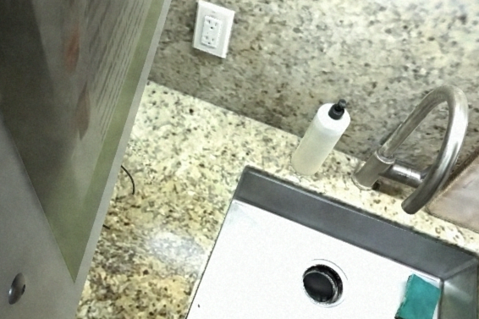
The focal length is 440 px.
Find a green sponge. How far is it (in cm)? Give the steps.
Pixel: (410, 312)
Edge pixels: (402, 299), (434, 310)
Size in pixels = sqrt((434 - 402)^2 + (310 - 299)^2) = 34 px
True size: about 7.1 cm
Depth = focal length * true size / size in pixels = 440 * 7.1 / 34 = 91.9 cm
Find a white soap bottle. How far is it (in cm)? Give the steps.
Pixel: (330, 133)
Edge pixels: (305, 132), (333, 148)
Size in pixels = sqrt((333 - 305)^2 + (148 - 132)^2) = 32 px
True size: about 6.0 cm
Depth = focal length * true size / size in pixels = 440 * 6.0 / 32 = 82.5 cm
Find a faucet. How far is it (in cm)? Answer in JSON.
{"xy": [373, 168], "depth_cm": 89.3}
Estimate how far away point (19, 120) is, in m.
0.091
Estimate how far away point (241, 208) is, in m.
1.063
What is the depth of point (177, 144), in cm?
94.9
